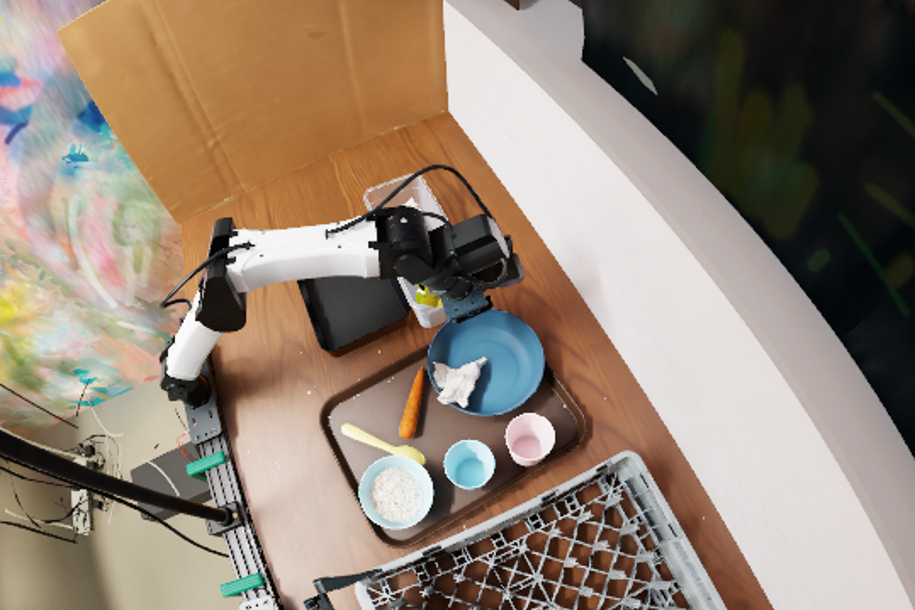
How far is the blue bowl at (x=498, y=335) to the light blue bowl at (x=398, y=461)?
29.7 cm
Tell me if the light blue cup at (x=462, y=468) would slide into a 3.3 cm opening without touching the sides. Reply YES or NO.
NO
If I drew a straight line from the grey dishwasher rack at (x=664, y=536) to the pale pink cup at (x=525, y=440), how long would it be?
28.9 cm
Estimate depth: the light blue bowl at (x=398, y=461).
74.1 cm
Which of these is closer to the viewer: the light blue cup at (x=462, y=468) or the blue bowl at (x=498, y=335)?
The light blue cup
